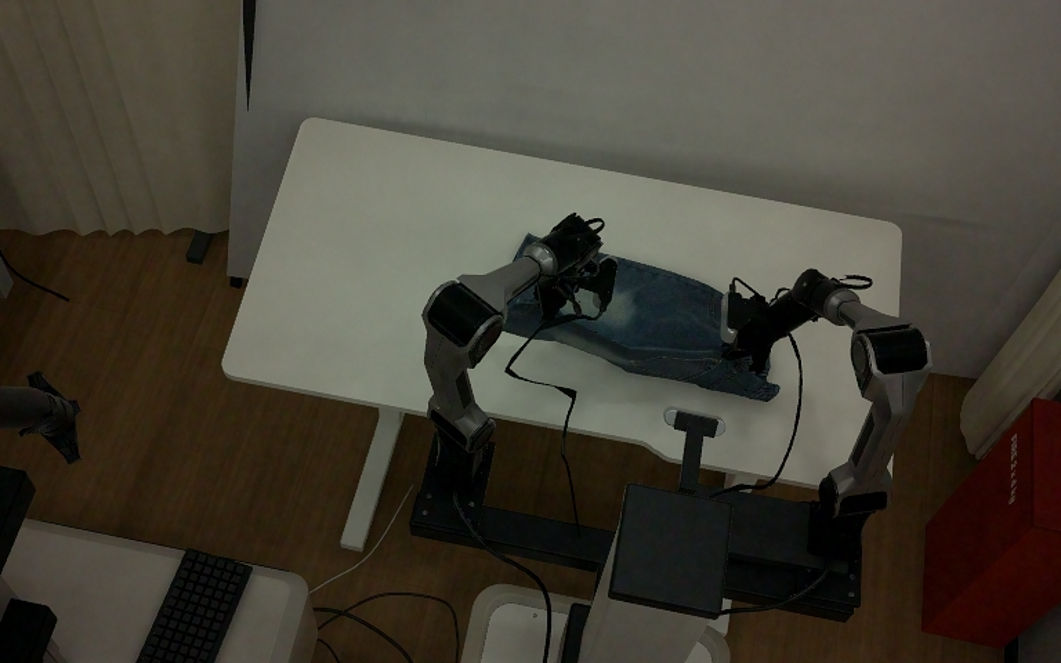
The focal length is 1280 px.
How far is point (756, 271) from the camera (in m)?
2.459
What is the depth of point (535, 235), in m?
2.466
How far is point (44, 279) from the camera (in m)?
3.192
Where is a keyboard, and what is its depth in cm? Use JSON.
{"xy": [201, 596], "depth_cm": 238.1}
